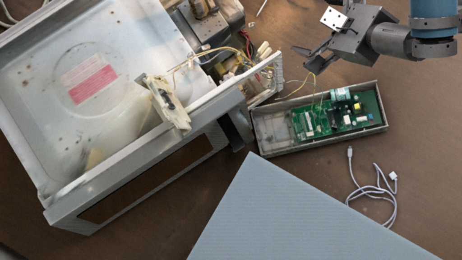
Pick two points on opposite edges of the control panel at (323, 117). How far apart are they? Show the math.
Physical span ≈ 27.2 cm
Endpoints: (255, 133), (382, 104)
Apparent span = sqrt((382 - 255)^2 + (133 - 104)^2) = 130 px
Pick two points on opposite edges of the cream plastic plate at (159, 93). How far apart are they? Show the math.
Physical span ≈ 12.7 cm
Endpoints: (144, 72), (188, 133)
Apparent span = sqrt((188 - 144)^2 + (133 - 72)^2) = 75 px
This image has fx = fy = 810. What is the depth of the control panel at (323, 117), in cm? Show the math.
Distance = focal length * physical span / apparent span = 810 * 27.2 / 130 = 169.5 cm
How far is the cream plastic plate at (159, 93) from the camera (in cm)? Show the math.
Distance = focal length * physical span / apparent span = 810 * 12.7 / 75 = 137.2 cm
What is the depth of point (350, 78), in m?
1.718
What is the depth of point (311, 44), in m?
1.739
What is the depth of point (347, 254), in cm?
116.9
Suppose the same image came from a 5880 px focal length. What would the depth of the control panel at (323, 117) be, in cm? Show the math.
Distance = focal length * physical span / apparent span = 5880 * 27.2 / 130 = 1230.3 cm
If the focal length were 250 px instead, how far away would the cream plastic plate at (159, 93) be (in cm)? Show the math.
Distance = focal length * physical span / apparent span = 250 * 12.7 / 75 = 42.3 cm
